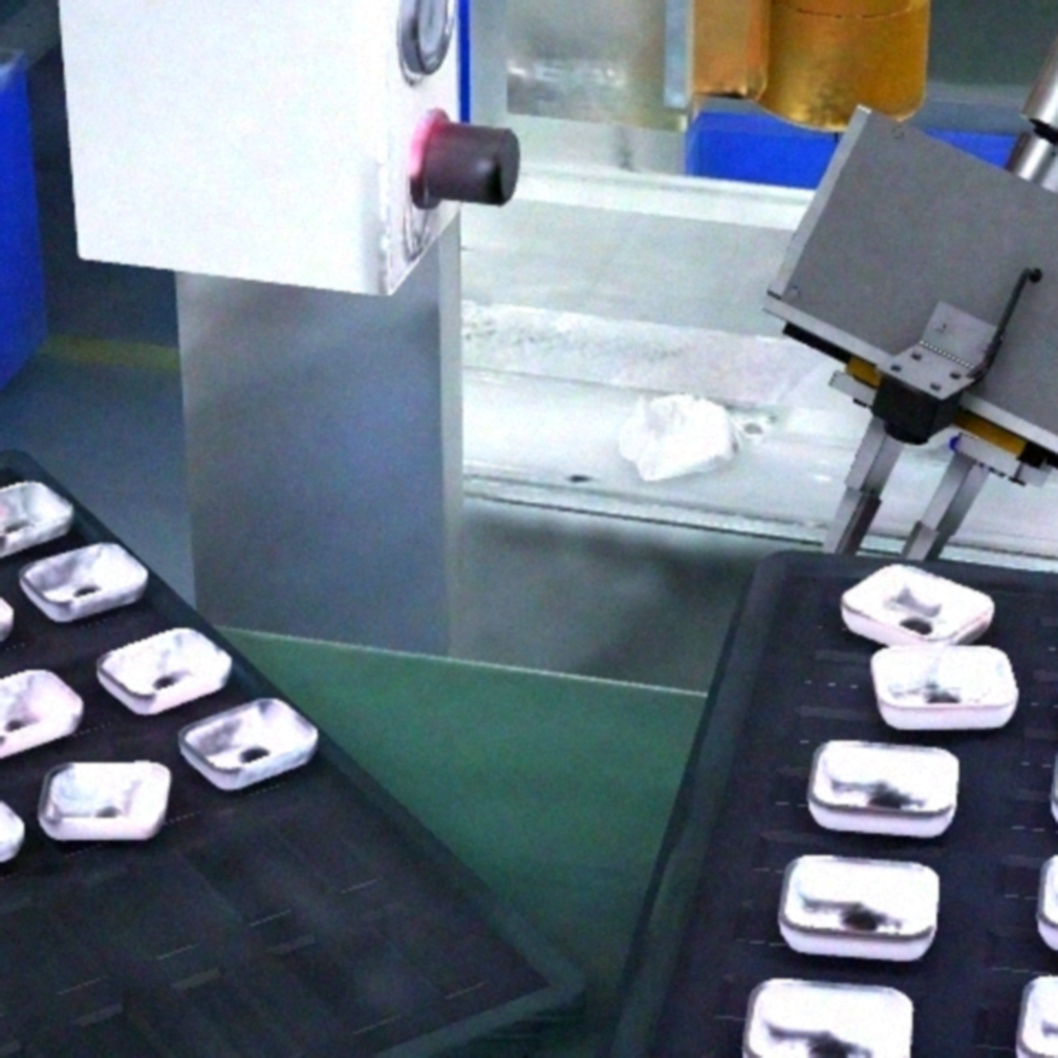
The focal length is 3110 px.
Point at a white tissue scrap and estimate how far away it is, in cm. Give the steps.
Position in the image: (675, 430)
Edges: (619, 443), (733, 421)
Size in pixels = √((733 - 619)² + (443 - 421)²) = 116 px
Real size ≈ 4.9 cm
Depth = focal length × real size / size in pixels = 3110 × 4.9 / 116 = 131.4 cm
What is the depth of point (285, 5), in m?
1.055
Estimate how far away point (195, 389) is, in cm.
124.0
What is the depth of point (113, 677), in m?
1.125
